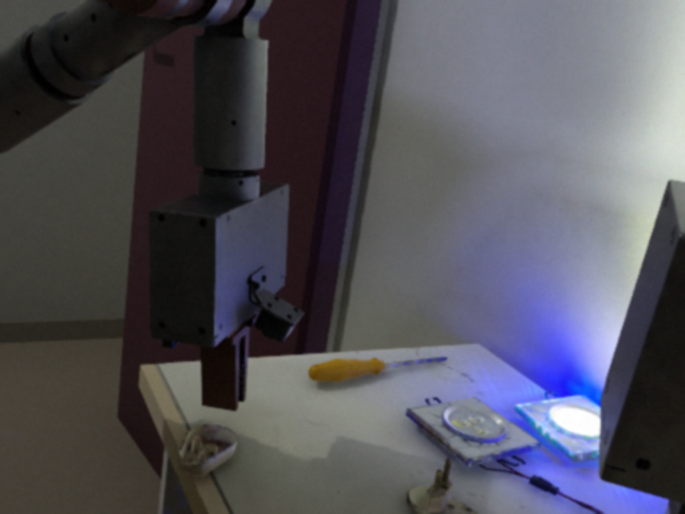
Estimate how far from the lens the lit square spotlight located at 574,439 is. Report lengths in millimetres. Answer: about 623 millimeters
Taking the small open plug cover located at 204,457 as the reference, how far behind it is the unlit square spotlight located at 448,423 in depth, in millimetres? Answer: about 82 millimeters
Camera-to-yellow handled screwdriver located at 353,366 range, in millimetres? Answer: about 693 millimeters
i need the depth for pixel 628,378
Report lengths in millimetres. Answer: about 203 millimeters
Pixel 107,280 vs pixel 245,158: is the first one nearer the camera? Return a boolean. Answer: false
